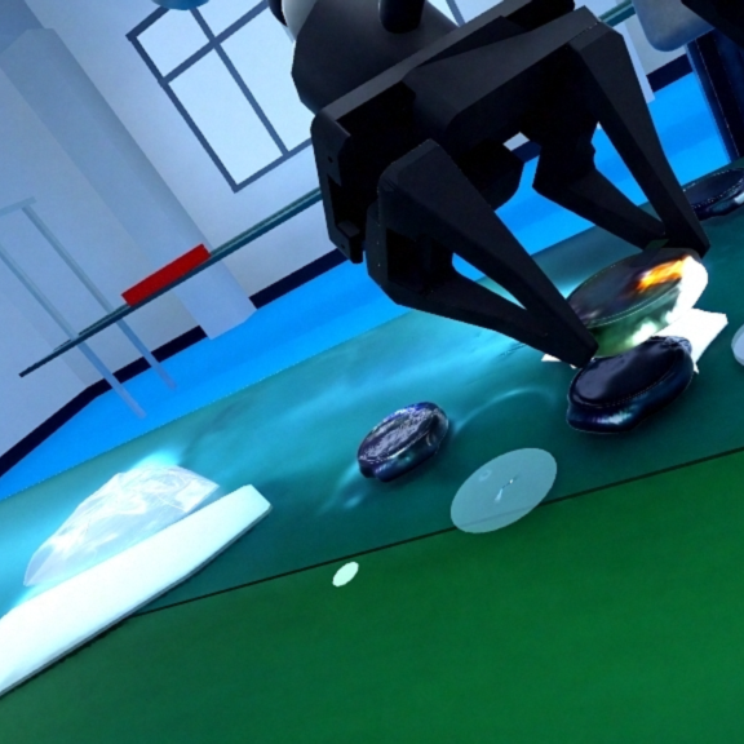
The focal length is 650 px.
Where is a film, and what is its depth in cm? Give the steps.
Location: (500, 492)
Edges: (453, 523), (553, 457)
Size in the image = sqrt((553 - 453)^2 + (523 - 457)^2) = 120 px
Actual size: about 4.4 cm
Depth = focal length * actual size / size in the image = 650 * 4.4 / 120 = 23.8 cm
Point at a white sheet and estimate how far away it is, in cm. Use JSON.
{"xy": [124, 590], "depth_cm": 34.1}
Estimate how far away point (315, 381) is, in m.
0.49
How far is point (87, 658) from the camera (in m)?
0.31
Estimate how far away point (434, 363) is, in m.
0.39
